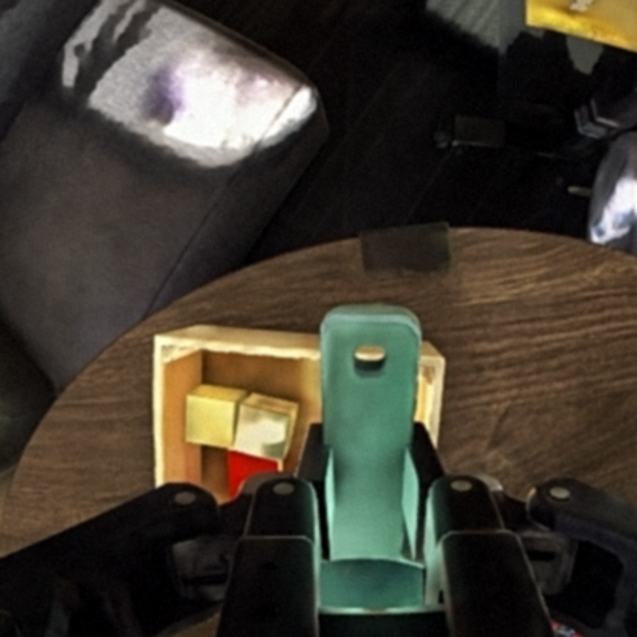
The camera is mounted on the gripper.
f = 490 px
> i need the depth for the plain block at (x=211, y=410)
Roughly 25.1 cm.
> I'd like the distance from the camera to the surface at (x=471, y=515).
Roughly 7.6 cm.
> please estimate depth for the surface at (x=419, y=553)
Roughly 9.8 cm.
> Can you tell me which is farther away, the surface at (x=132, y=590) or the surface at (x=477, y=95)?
The surface at (x=477, y=95).
